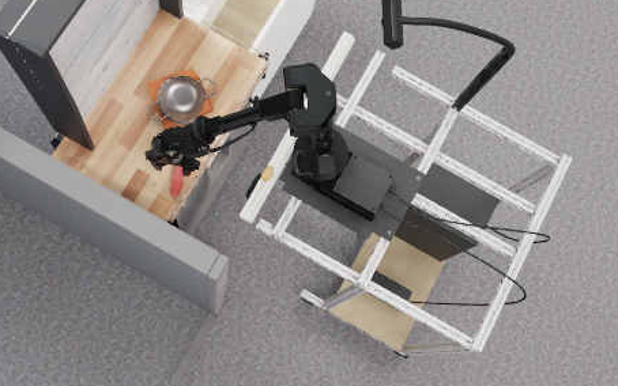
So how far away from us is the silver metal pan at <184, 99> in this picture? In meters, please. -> Approximately 1.32 meters
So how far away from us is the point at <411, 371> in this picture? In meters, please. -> Approximately 1.88 meters
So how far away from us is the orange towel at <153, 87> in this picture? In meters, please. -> Approximately 1.35 meters
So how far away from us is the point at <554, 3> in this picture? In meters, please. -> Approximately 2.25 meters
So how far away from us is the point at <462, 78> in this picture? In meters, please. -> Approximately 2.14 meters
